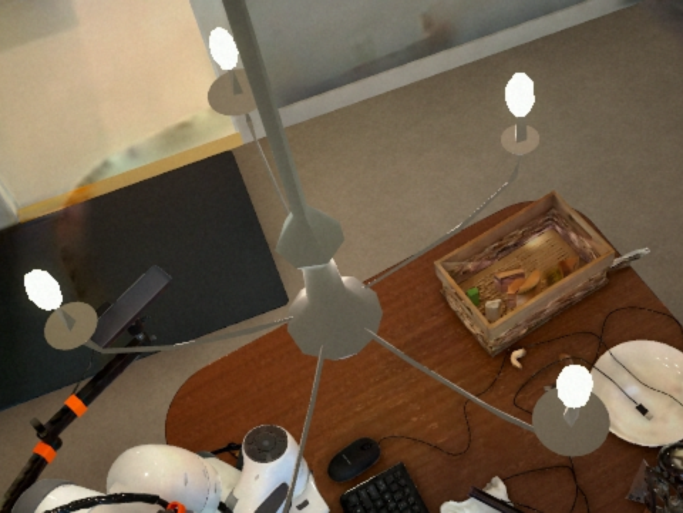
Input: The black mouse at column 343, row 462 from the wooden woven crate at column 471, row 268, distance?
A. 49 cm B. 106 cm
Output: A
Input: The spot at pixel column 670, row 255 from the dark spiky sculpture at column 678, row 506, distance?
A. 210 cm B. 146 cm C. 101 cm D. 70 cm
Output: B
Input: The spot at pixel column 333, row 512 from the spot at pixel column 558, row 344, distance?
A. 35 cm B. 138 cm C. 87 cm D. 56 cm
Output: D
Input: The spot at pixel column 589, row 136 from the spot at pixel column 93, row 431, distance?
A. 39 cm B. 109 cm C. 182 cm D. 65 cm
Output: C
Input: The spot at pixel column 625, row 127 from the spot at pixel column 229, row 502, distance?
A. 218 cm B. 444 cm
Output: A
Input: Guess how far the wooden woven crate at column 471, row 268 is from the lens.
A. 136 cm B. 204 cm
Output: B
